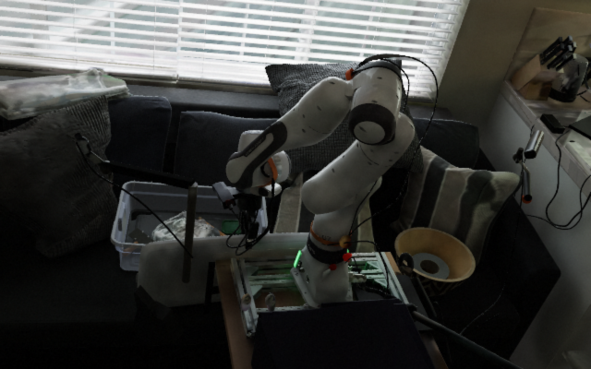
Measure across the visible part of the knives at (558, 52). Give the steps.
True span ~ 11.0 cm
Edge pixels: (551, 44), (568, 63)
Apparent span = sqrt((568 - 551)**2 + (63 - 44)**2) = 25 px
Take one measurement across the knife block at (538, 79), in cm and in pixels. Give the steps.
True span ~ 17.4 cm
Edge pixels: (521, 95), (551, 68)
Apparent span = sqrt((551 - 521)**2 + (95 - 68)**2) = 40 px
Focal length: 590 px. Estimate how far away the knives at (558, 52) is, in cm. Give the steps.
Distance = focal length * true span / apparent span = 590 * 11.0 / 25 = 259.6 cm
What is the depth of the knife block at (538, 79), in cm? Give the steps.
Distance = focal length * true span / apparent span = 590 * 17.4 / 40 = 256.6 cm
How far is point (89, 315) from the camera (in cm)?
193.5
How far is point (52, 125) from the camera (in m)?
2.080
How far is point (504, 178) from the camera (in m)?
2.388
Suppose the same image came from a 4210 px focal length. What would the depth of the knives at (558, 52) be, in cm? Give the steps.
Distance = focal length * true span / apparent span = 4210 * 11.0 / 25 = 1852.4 cm
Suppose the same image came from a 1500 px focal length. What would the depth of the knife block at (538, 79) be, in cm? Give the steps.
Distance = focal length * true span / apparent span = 1500 * 17.4 / 40 = 652.5 cm
